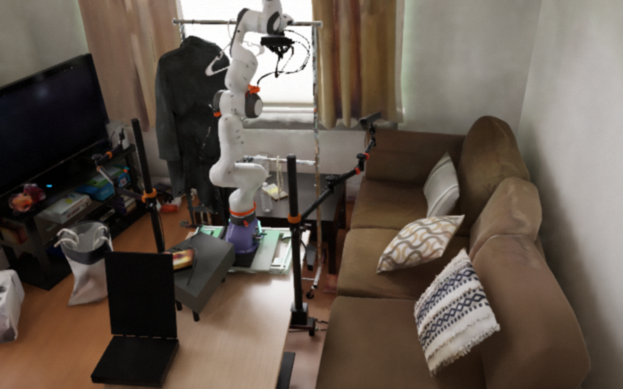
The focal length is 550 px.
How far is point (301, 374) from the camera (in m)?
2.92
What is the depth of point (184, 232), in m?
4.05
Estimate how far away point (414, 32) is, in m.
3.59
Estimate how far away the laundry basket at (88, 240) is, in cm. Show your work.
Real span: about 49.6 cm
Edge pixels: (79, 222), (93, 301)
Span in pixels = sqrt((93 - 79)^2 + (301 - 222)^2) = 80 px
Distance = focal length * real span / span in pixels = 550 * 49.6 / 80 = 341.0 cm
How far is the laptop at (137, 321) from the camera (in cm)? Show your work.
Real span: about 45.9 cm
Edge pixels: (132, 381), (144, 253)
Span in pixels = sqrt((144 - 132)^2 + (381 - 253)^2) = 129 px
Distance = focal length * real span / span in pixels = 550 * 45.9 / 129 = 195.7 cm
